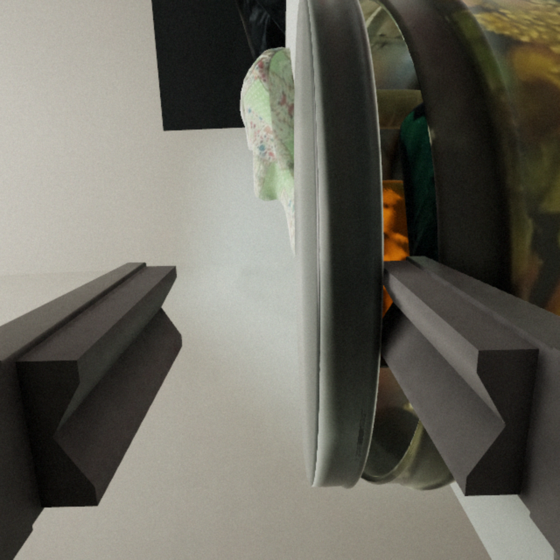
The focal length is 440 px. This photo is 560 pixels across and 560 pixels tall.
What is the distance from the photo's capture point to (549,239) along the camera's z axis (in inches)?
3.92

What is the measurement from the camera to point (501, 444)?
0.187ft

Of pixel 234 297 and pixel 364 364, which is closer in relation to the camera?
pixel 364 364

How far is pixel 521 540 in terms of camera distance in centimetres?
17.4

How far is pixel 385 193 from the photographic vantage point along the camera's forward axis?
21.3 centimetres

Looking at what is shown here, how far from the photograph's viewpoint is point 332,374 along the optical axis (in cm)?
10.5

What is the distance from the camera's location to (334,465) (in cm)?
12.5

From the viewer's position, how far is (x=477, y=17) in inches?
4.54

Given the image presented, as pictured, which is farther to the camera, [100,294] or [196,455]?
[196,455]

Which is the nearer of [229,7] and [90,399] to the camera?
[90,399]

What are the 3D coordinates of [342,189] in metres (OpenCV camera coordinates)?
(0.014, -0.020, 0.097)

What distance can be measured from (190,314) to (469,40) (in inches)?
45.33

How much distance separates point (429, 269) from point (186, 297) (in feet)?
4.083

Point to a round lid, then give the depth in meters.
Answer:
[354,191], 0.097 meters

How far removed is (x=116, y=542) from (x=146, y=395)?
2.253ft

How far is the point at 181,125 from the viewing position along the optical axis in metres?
0.982

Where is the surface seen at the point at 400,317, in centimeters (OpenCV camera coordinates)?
(2.8, 0.9, 10.2)
